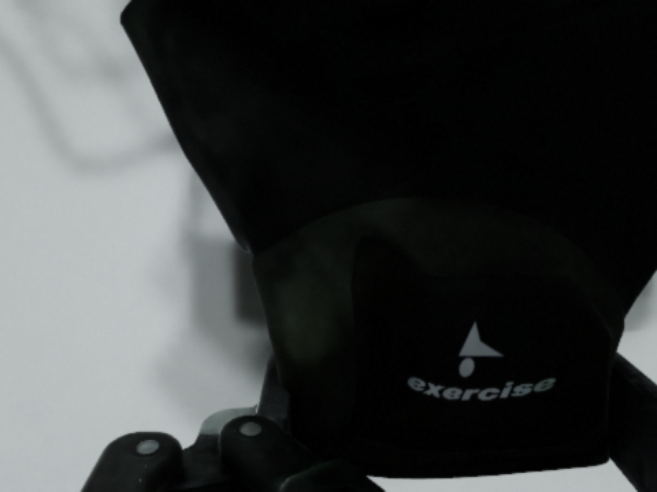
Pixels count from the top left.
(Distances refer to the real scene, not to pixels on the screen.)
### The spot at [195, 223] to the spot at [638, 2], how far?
0.139 metres.

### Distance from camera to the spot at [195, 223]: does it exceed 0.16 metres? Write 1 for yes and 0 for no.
1

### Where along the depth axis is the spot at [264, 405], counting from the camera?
0.127 metres.

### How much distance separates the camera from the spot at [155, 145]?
0.194 metres.

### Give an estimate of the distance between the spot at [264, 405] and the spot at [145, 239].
0.096 metres.

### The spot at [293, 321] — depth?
0.129 metres.

